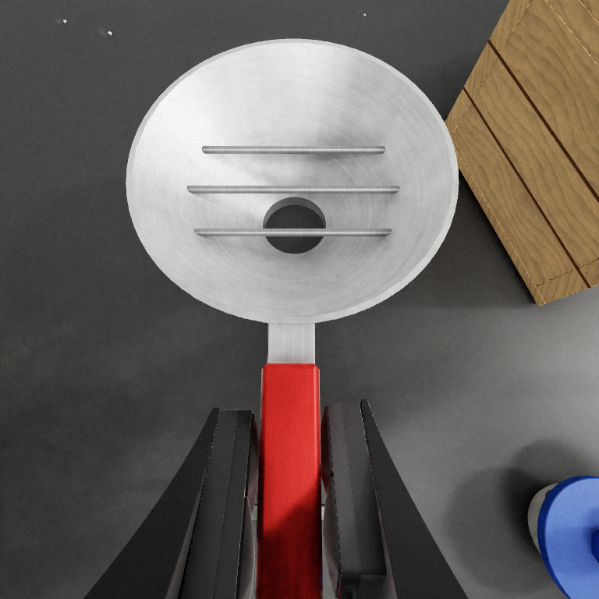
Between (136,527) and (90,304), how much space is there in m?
0.12

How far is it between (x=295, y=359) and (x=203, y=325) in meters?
0.11

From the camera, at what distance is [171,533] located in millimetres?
60

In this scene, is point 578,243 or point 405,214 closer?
point 405,214

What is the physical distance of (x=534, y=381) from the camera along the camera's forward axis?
18.0 cm

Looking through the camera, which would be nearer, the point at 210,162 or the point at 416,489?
the point at 210,162

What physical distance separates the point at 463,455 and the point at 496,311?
3.30 inches

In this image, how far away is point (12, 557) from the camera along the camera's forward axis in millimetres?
158

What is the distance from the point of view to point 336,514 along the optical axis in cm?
7.2

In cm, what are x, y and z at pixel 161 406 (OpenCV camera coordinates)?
(-7.6, 5.9, 17.7)

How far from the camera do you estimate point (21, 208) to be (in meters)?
0.21

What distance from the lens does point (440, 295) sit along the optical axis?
0.19 metres

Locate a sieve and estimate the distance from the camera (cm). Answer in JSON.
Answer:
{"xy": [263, 96], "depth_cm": 13.4}

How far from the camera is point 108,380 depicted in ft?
0.59

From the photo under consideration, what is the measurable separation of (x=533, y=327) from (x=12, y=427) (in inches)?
11.73

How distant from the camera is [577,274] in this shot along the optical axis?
6.18 inches

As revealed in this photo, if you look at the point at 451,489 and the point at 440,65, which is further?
the point at 440,65

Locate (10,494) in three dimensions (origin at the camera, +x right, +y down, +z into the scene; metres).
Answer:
(-0.149, 0.101, 0.166)
